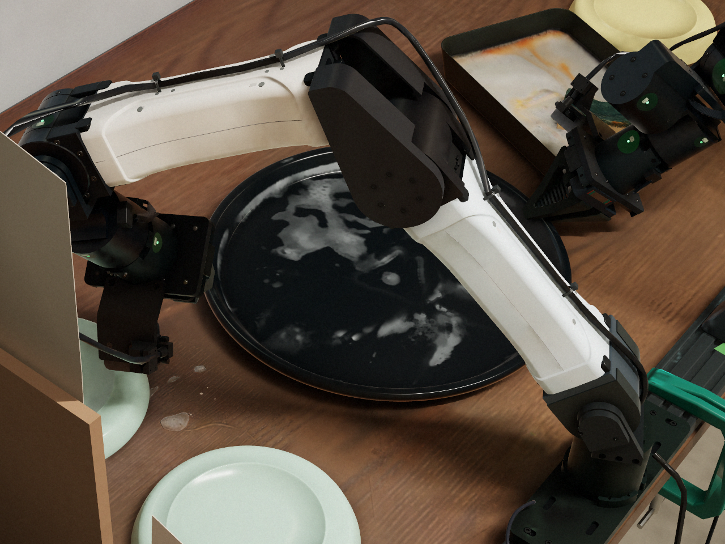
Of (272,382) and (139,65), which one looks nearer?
(272,382)

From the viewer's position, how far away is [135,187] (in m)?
1.470

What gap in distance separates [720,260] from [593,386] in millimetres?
427

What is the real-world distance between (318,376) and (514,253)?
0.301 meters

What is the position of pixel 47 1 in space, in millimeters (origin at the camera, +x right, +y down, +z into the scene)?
(-339, -290, 1529)

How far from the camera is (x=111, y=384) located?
1239 mm

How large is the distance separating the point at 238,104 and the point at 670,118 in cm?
51.4

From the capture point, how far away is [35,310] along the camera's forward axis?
1.443 feet

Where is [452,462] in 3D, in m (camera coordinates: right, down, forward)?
(0.078, 0.164, 1.227)

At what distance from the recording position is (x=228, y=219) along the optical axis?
1.419 m

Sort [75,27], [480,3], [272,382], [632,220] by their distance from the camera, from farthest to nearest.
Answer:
[480,3] → [75,27] → [632,220] → [272,382]

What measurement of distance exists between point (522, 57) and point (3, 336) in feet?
4.175

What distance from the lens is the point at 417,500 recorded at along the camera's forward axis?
1.194 m

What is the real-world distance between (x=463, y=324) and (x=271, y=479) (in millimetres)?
272

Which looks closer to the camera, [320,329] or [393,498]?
[393,498]

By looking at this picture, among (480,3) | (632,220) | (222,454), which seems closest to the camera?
(222,454)

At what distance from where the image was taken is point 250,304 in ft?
4.424

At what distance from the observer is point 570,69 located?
165.7cm

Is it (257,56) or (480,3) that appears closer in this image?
(257,56)

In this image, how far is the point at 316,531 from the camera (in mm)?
1137

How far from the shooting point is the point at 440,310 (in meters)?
1.360

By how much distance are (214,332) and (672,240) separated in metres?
0.485

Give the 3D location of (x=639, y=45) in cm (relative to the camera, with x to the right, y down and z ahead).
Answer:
(32.9, -27.0, 169.2)
